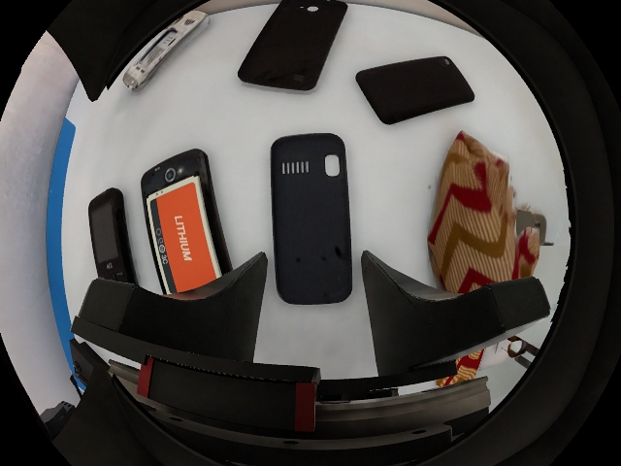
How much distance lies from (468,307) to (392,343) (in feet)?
0.188

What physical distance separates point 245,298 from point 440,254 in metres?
0.129

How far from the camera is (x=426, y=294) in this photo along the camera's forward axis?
70 mm

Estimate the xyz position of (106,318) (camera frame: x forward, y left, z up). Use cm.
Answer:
(3.3, 4.4, -1.8)

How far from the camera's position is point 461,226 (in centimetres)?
12.1

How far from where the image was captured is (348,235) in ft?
0.506

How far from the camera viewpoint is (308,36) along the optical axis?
0.508ft

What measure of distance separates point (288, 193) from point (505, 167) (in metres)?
0.178

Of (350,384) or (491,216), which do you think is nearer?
(350,384)

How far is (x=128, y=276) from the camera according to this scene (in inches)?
6.01

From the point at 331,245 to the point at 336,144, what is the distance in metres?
0.072

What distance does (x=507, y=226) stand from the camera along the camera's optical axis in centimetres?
11.9

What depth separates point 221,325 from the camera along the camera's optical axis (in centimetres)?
8.1

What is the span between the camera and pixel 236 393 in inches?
1.08

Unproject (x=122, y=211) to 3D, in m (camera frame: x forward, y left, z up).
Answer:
(0.159, 0.171, 0.020)

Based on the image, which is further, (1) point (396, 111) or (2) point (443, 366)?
(1) point (396, 111)

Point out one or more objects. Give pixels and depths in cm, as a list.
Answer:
- black open back phone (151,179): 15.4 cm
- white open phone (157,54): 15.7 cm
- black keypad phone (109,253): 15.3 cm
- black back cover (295,58): 15.6 cm
- orange phone battery (176,237): 15.4 cm
- zigzag patterned cloth (463,235): 12.0 cm

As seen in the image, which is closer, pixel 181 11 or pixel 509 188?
pixel 181 11
